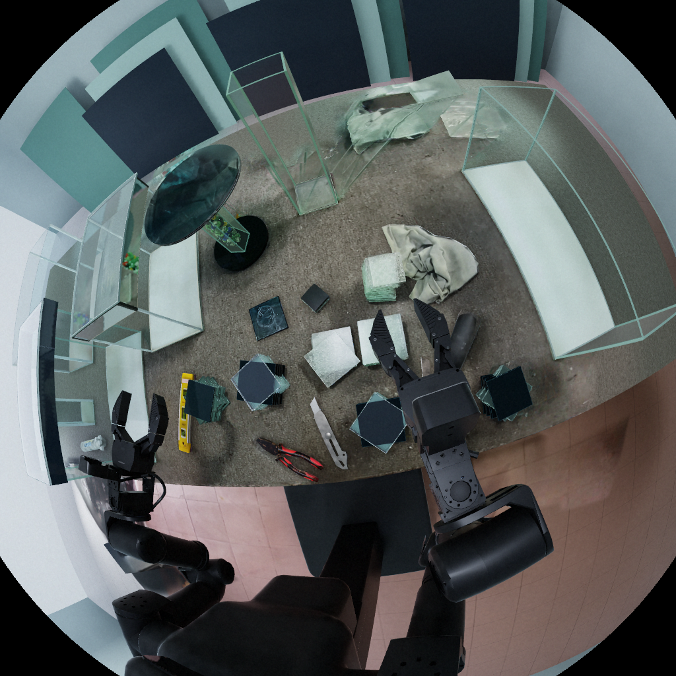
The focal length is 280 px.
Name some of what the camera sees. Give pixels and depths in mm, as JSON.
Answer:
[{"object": "glass stand", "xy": [210, 185], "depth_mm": 472}, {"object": "tall clear glass vessel", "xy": [267, 85], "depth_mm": 317}, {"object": "crumpled beige-grey cloth", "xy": [419, 256], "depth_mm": 599}, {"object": "glass tank", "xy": [566, 191], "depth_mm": 310}]

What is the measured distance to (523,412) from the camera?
524 mm

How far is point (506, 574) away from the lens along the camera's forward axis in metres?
0.163

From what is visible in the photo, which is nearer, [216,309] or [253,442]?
[253,442]

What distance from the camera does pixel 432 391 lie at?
0.293 metres

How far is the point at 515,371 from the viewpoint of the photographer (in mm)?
481

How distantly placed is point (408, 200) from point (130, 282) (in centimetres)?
71.0

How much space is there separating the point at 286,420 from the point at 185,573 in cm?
52.3

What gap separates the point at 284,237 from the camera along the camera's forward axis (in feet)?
2.355

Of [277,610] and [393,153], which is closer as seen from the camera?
[277,610]

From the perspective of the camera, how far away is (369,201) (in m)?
0.686

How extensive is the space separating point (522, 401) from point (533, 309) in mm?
236

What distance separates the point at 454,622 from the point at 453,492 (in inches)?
9.99

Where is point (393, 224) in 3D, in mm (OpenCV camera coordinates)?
(142, -290, 657)

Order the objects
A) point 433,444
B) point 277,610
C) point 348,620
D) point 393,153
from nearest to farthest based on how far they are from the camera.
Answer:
point 433,444, point 277,610, point 348,620, point 393,153

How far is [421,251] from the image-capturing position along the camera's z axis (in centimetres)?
60.1

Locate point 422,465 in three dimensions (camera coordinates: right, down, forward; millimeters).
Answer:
(189, 285, 555)

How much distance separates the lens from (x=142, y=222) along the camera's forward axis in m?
0.532
